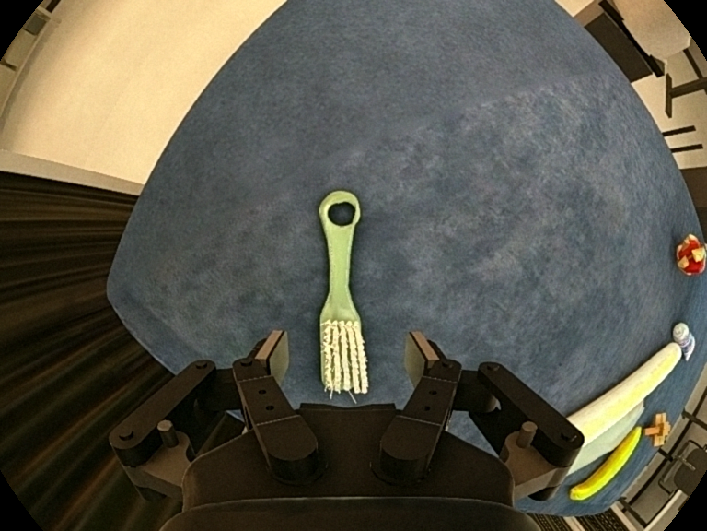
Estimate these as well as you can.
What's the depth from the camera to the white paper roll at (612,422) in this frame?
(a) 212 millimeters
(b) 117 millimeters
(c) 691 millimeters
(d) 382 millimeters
(a) 212 millimeters

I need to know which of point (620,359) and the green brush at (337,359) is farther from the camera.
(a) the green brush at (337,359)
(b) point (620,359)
(b) point (620,359)

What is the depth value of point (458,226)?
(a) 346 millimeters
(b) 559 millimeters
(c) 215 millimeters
(c) 215 millimeters

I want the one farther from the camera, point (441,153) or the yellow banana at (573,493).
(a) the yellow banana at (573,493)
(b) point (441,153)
(a) the yellow banana at (573,493)

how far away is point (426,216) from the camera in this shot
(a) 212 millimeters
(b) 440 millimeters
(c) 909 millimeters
(a) 212 millimeters

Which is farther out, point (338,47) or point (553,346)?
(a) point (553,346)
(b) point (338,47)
(a) point (553,346)

